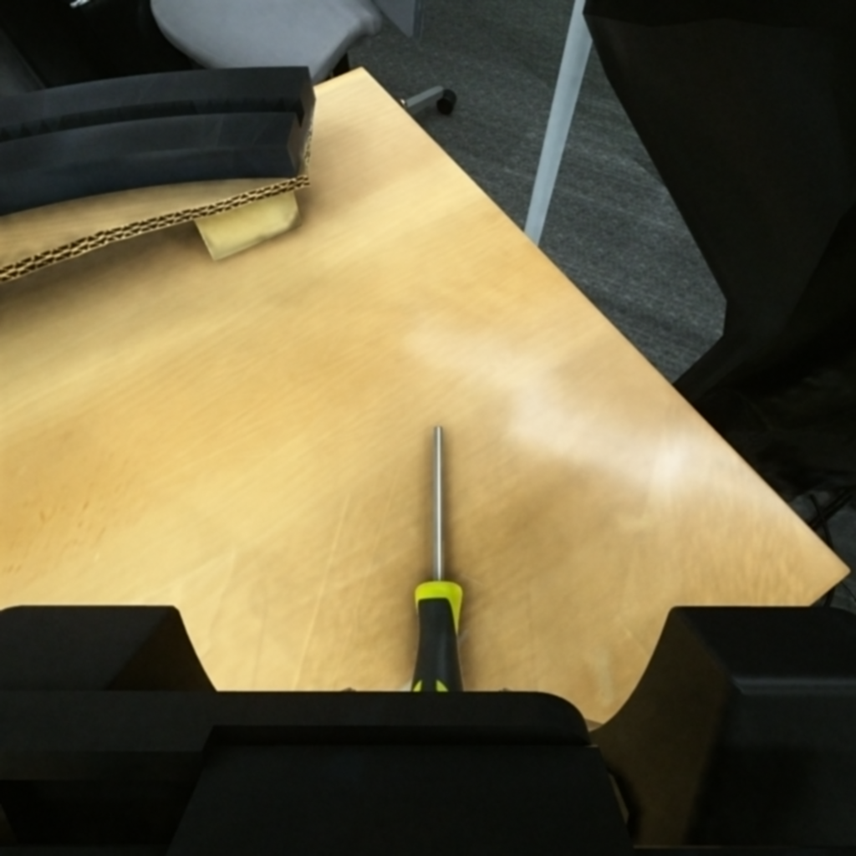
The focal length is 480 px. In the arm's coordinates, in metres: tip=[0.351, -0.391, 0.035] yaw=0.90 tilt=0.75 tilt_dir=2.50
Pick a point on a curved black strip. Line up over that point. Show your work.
Curved black strip: pixel (155, 168)
Going straight down, the gripper lands at: (430, 686)
Offset right in the image ≈ -0.141 m
Offset up in the image ≈ 0.240 m
Image right, in the arm's axes = (cos(yaw), sin(yaw)) = (cos(0.90), sin(0.90)) = (0.622, 0.783)
Image up, in the arm's axes = (-sin(yaw), cos(yaw)) = (-0.783, 0.622)
Move = offset right × image right + offset up × image up = -0.141 × (0.622, 0.783) + 0.240 × (-0.783, 0.622) = (-0.276, 0.039) m
New position = tip + move = (0.351, -0.391) + (-0.276, 0.039) = (0.075, -0.352) m
Length of the move = √((-0.276)² + 0.039²) = 0.279 m
Lined up before the move (within 0.02 m)? 0.279 ≥ 0.02, so no
